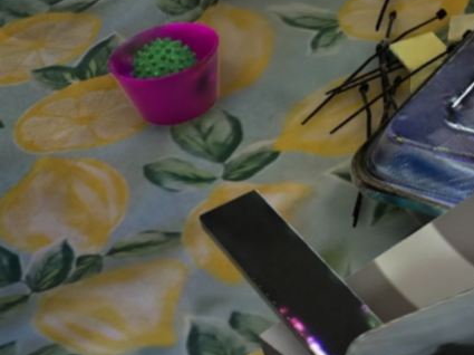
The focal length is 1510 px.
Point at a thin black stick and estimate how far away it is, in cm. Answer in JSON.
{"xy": [443, 11], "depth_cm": 81.9}
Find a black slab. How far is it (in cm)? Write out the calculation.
Location: (321, 329)
Endpoints: (309, 353), (362, 302)
Size in pixels = sqrt((362 - 309)^2 + (353 - 302)^2) = 74 px
Real size ≈ 2.3 cm
Depth = focal length * real size / size in pixels = 1510 * 2.3 / 74 = 46.9 cm
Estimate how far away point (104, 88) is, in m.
0.838
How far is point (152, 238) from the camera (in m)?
0.720
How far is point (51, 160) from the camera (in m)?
0.785
